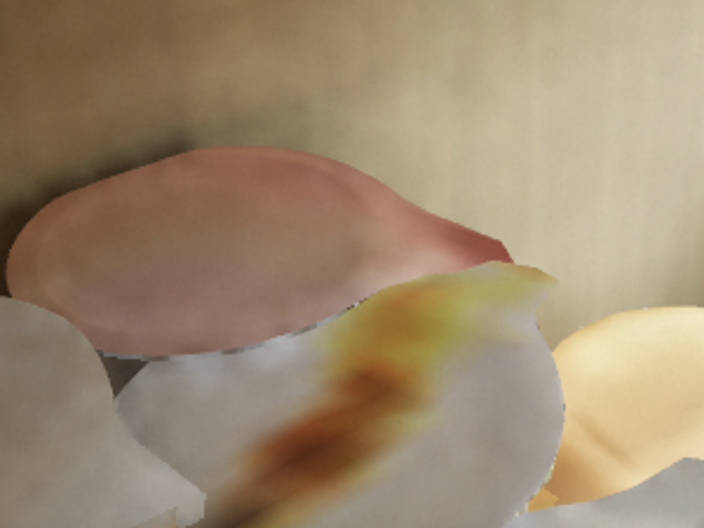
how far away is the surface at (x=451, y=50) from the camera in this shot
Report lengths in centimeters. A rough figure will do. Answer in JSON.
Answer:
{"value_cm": 15}
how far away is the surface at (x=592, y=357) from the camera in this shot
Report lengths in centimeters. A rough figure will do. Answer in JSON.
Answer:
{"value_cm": 15}
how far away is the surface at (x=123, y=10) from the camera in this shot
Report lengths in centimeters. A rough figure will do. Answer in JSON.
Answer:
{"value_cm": 13}
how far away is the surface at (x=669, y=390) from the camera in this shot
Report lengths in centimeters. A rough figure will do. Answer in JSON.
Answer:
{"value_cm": 15}
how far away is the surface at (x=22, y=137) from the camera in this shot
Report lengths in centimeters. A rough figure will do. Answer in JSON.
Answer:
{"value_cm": 13}
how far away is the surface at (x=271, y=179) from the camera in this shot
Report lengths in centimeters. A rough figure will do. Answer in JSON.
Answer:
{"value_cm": 13}
